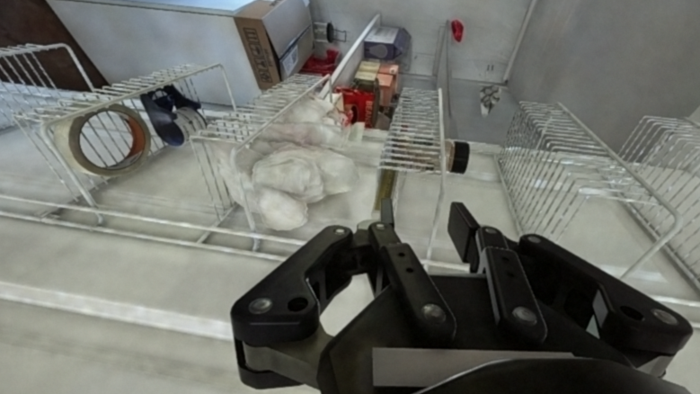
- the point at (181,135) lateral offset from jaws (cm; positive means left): 34.2
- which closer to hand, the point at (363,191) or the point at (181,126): point at (363,191)
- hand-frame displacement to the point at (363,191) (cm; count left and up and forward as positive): [5.1, -7.3, 23.1]
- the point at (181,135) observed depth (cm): 42.5
